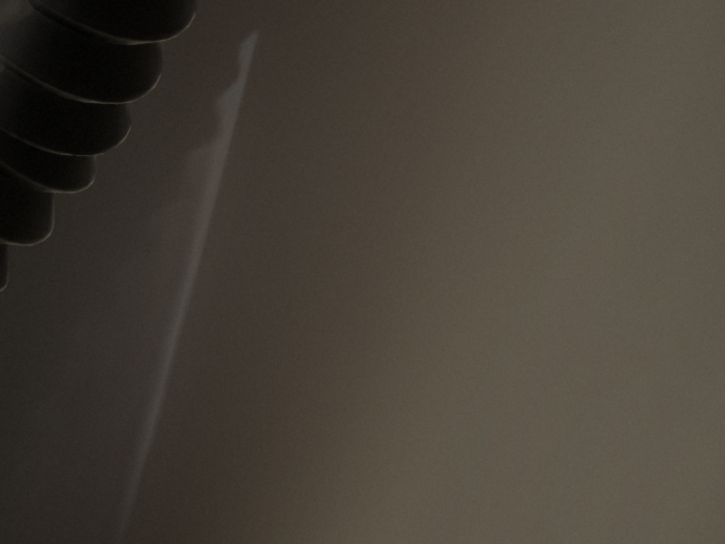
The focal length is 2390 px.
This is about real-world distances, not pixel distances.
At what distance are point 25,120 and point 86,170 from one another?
0.72 inches

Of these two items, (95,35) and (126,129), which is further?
(126,129)

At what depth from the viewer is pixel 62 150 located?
0.29m

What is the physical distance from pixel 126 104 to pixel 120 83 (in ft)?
0.04

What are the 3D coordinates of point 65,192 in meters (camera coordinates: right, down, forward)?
(-0.038, -0.010, 0.302)

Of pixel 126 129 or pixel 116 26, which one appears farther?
pixel 126 129

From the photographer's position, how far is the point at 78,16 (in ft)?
0.93

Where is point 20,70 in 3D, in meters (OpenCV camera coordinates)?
(-0.041, -0.024, 0.285)

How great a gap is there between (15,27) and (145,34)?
1.6cm

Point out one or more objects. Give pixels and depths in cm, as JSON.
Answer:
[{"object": "corrugated drain hose", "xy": [135, 8], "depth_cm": 28.7}]

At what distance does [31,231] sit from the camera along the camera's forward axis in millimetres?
304

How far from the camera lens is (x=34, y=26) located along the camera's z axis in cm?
28.4

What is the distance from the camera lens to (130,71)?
29.6 cm

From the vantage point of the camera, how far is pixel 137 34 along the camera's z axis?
28.9 centimetres

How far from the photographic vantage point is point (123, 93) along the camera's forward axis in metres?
0.29

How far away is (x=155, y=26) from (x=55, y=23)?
0.01 m

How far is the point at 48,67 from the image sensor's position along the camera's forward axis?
285 millimetres

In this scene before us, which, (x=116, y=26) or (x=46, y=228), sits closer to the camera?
(x=116, y=26)
